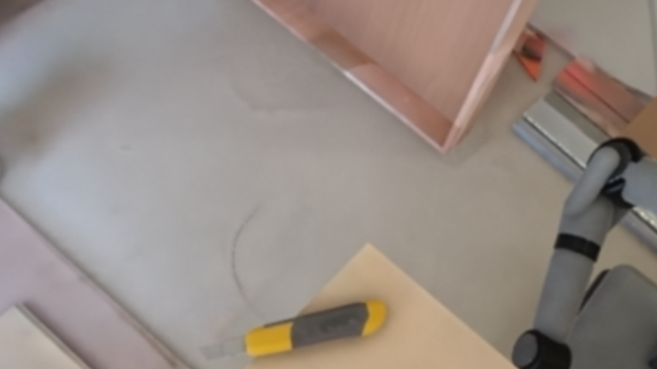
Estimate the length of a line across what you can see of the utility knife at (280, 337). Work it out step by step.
True span ≈ 17.5 cm
Endpoints: (203, 355), (385, 313)
Apparent span = sqrt((385 - 203)^2 + (355 - 313)^2) = 187 px
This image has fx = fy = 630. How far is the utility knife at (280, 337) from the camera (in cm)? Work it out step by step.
Depth = focal length * true span / apparent span = 630 * 17.5 / 187 = 59.0 cm
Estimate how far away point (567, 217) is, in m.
0.901
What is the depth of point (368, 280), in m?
0.665
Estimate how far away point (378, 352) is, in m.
0.630
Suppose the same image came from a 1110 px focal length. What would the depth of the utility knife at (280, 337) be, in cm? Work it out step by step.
Depth = focal length * true span / apparent span = 1110 * 17.5 / 187 = 103.9 cm
